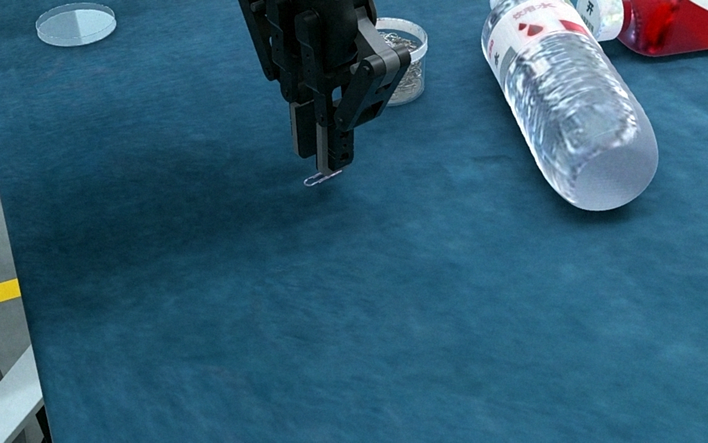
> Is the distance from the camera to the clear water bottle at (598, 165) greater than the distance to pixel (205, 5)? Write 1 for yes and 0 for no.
0
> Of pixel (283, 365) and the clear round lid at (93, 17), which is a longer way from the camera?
The clear round lid at (93, 17)
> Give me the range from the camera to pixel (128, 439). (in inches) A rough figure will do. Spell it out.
Fifteen inches
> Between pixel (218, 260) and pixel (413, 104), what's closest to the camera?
Pixel (218, 260)
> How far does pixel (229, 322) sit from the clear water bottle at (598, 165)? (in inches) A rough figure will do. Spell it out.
Nine inches
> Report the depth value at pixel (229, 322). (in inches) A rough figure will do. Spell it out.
Seventeen inches
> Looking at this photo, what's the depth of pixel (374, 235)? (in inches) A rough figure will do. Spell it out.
Nineteen inches
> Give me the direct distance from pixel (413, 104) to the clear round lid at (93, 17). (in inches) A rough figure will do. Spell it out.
Eleven inches
